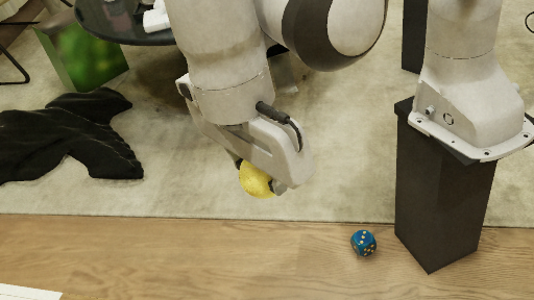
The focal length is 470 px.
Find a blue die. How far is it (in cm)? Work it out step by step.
Location: (358, 242)
Opposite edges: (357, 231), (369, 255)
Span in pixels = √((369 - 357)² + (255 - 231)²) = 27 px
Physical span ≈ 6.6 cm
Distance = focal length × physical span / span in pixels = 470 × 6.6 / 27 = 114.9 cm
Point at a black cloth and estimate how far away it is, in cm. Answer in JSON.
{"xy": [37, 156], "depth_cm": 167.7}
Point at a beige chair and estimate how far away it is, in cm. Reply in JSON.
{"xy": [24, 73], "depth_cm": 209.3}
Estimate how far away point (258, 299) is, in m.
1.150
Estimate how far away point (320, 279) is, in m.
1.161
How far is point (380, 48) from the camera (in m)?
1.857
